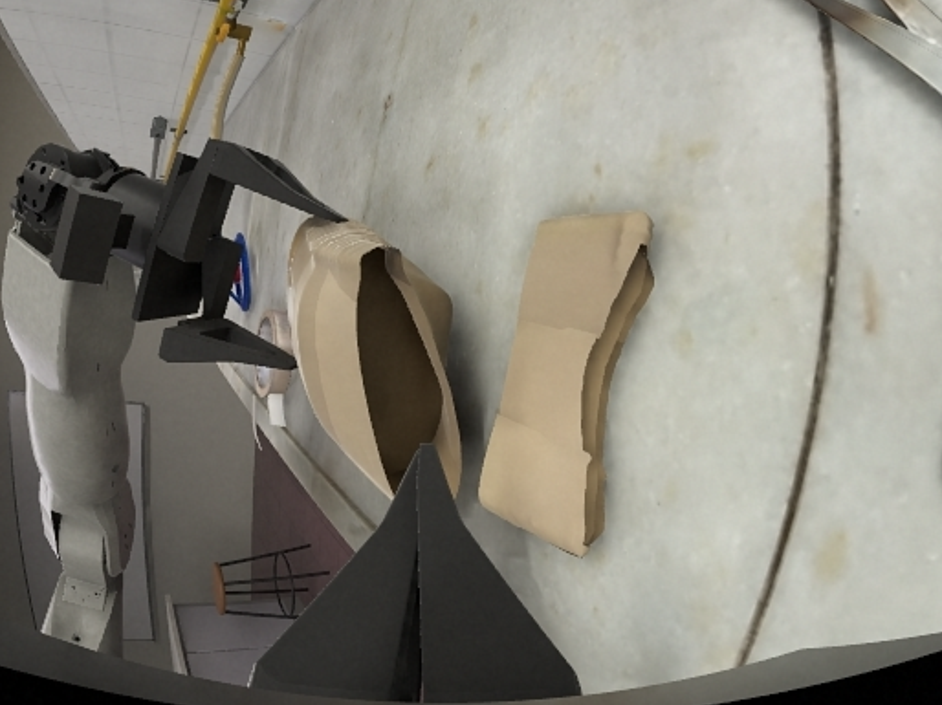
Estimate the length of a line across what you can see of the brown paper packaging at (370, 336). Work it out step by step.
Physical size ≈ 11.6 cm
Endpoints: (364, 225), (380, 488)
Size in pixels = √((380 - 364)² + (488 - 225)²) = 263 px
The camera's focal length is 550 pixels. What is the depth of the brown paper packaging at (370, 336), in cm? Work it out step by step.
Distance from the camera = focal length × physical size / size in pixels = 550 × 11.6 / 263 = 24.3 cm
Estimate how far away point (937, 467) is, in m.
0.092
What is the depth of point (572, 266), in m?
0.197
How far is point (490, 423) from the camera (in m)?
0.254
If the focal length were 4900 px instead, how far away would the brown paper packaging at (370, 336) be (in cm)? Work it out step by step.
Distance from the camera = focal length × physical size / size in pixels = 4900 × 11.6 / 263 = 216.1 cm
